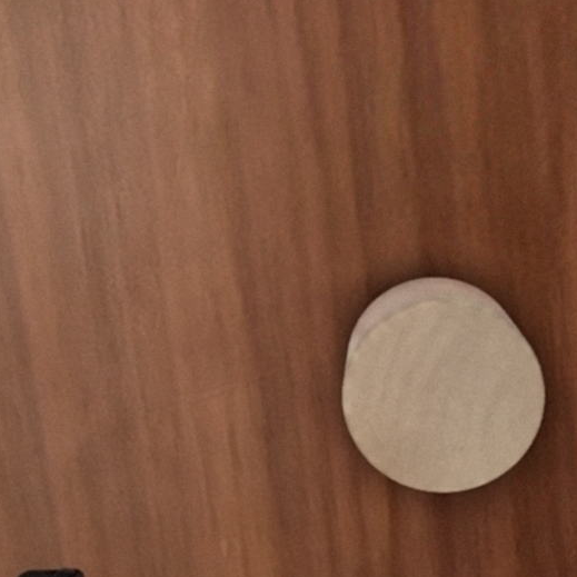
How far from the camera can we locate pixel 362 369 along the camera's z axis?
17.3 centimetres

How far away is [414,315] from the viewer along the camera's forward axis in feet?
0.56

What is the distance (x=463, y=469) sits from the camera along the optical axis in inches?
6.84

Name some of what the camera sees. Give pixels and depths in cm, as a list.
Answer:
- wooden cylinder (445,403): 17.3 cm

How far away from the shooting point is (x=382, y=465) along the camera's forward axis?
0.17 metres

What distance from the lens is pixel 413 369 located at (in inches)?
6.79

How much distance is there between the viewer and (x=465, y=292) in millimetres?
183

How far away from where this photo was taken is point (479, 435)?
173 mm

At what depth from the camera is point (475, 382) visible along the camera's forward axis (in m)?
0.17
